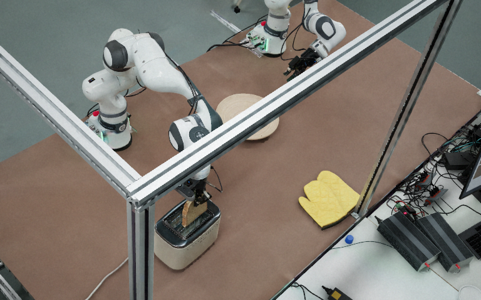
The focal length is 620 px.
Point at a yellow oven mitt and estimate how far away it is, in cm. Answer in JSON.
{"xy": [317, 207], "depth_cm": 262.8}
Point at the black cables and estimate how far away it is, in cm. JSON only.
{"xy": [418, 196], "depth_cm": 276.4}
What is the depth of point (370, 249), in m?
2.557
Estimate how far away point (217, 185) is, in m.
2.668
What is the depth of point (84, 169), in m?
2.636
